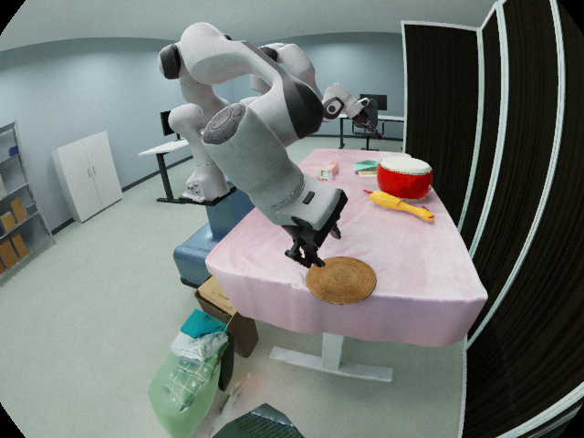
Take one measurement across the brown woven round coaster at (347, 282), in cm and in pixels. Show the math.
Real size ≈ 15.5 cm
Opposite edges: (305, 280), (376, 280)
Size in the image = 376 - 305 = 71 px
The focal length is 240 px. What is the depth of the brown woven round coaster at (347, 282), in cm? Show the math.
Depth = focal length × real size / size in the image = 240 × 15.5 / 71 = 52.4 cm
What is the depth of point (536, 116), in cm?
48.8
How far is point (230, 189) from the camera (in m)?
0.991
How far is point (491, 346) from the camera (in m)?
0.623
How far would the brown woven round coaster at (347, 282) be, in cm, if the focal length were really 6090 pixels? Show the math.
Depth = focal length × real size / size in the image = 6090 × 15.5 / 71 = 1329.5 cm
